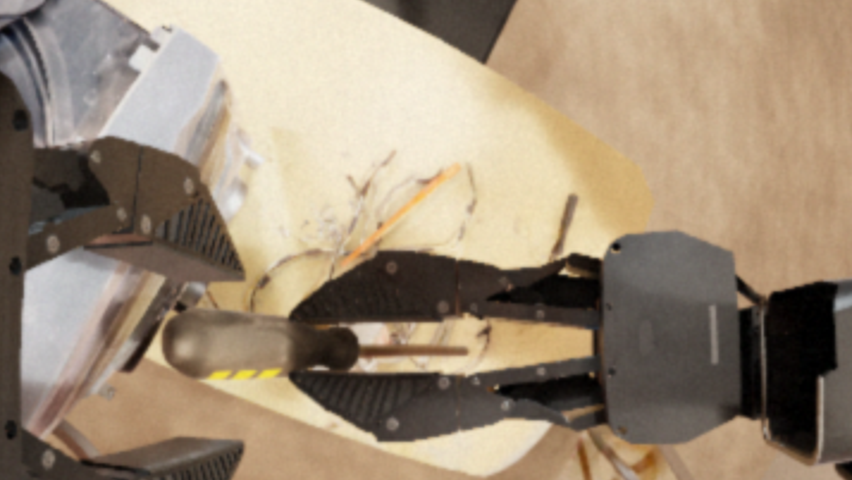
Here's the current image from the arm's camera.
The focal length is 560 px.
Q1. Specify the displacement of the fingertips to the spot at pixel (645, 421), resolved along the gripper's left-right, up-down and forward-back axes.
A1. 16.1 cm to the right, then 2.3 cm down, then 0.5 cm forward

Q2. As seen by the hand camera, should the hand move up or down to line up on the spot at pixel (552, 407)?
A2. down

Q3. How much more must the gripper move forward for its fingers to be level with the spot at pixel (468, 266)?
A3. 2.9 cm

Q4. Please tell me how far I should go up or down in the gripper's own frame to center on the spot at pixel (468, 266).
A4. 4.0 cm up

